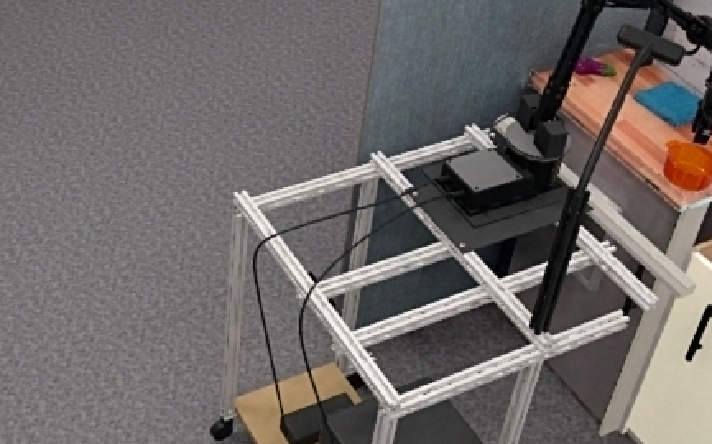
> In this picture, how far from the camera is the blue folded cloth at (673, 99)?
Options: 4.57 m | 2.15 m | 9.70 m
2.15 m
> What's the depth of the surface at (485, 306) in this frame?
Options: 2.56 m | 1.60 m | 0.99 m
2.56 m
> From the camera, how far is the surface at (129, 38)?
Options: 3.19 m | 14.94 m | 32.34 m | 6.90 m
3.19 m
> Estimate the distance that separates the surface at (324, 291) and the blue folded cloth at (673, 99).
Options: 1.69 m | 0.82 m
0.82 m
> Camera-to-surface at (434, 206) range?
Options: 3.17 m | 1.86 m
1.86 m
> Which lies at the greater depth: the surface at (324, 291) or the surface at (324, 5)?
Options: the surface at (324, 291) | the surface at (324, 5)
the surface at (324, 5)
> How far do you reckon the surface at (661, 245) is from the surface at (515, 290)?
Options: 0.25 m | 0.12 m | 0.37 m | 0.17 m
0.37 m
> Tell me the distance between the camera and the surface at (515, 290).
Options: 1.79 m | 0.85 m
1.79 m
